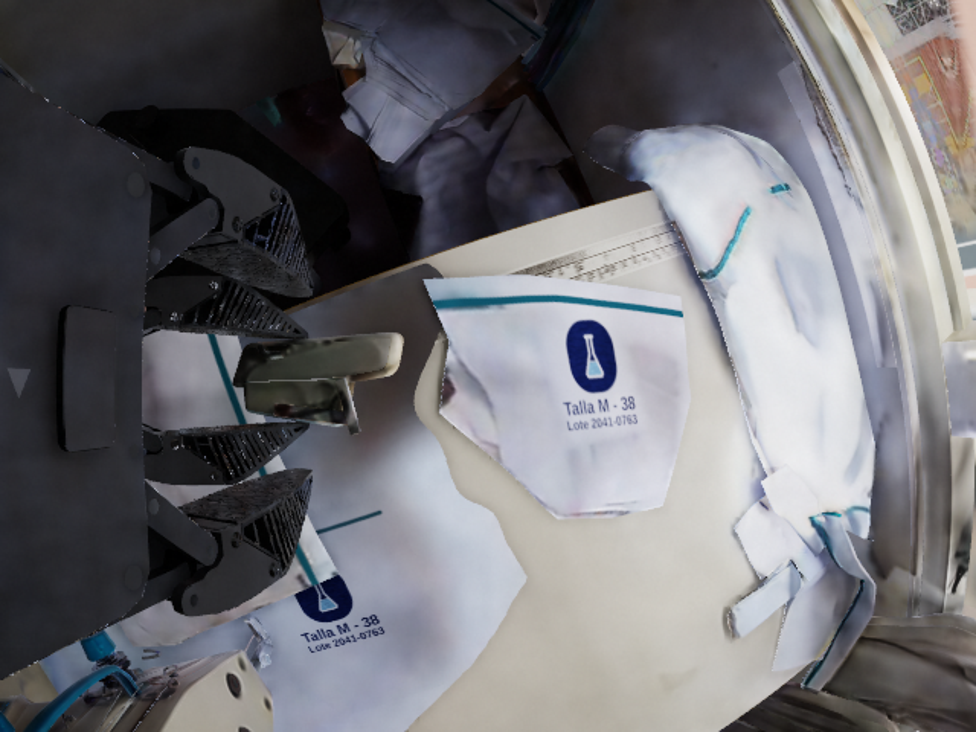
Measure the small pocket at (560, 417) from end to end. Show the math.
Real size: about 17.5 cm
Edges: (554, 277), (566, 518)
Size in pixels = sqrt((566 - 554)^2 + (518 - 277)^2) = 241 px
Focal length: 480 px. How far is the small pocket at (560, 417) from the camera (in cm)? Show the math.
Distance from the camera = focal length * real size / size in pixels = 480 * 17.5 / 241 = 34.9 cm
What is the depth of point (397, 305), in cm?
31.5
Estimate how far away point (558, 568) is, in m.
0.336
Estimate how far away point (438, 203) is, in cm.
64.6
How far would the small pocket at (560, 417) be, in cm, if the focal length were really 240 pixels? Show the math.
Distance from the camera = focal length * real size / size in pixels = 240 * 17.5 / 241 = 17.4 cm
